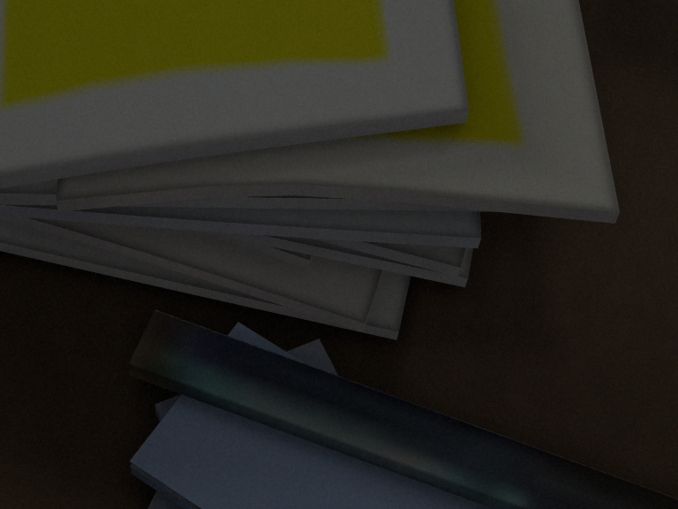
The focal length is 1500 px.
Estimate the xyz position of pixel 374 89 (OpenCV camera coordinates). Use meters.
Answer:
(0.007, -0.031, 0.285)

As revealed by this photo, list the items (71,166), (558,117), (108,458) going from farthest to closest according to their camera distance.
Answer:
(108,458)
(558,117)
(71,166)

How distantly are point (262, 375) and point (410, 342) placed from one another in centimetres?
4.4

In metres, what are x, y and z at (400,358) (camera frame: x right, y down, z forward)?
(0.014, 0.023, 0.332)

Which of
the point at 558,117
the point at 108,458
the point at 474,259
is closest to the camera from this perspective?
the point at 558,117

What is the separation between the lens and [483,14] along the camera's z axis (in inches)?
11.97

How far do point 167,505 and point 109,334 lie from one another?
4.3cm

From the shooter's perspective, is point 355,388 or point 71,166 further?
point 355,388

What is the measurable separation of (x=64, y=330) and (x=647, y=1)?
0.567 feet

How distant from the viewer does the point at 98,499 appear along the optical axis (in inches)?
12.22

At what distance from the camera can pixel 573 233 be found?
351 mm

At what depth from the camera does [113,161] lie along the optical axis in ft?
0.898

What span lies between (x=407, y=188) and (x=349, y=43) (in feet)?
0.103

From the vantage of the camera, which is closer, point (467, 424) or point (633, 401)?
point (467, 424)

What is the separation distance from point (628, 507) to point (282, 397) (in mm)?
72

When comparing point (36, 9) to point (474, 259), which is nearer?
point (36, 9)

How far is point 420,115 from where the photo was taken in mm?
283

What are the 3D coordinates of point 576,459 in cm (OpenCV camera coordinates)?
(5.1, 4.4, 32.4)

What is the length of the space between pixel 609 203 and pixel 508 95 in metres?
0.030

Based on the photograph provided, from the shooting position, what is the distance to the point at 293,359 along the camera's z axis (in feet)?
1.027

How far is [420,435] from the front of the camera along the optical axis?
0.983 ft

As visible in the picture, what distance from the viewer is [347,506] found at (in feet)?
0.978

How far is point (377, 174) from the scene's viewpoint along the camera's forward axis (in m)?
0.283
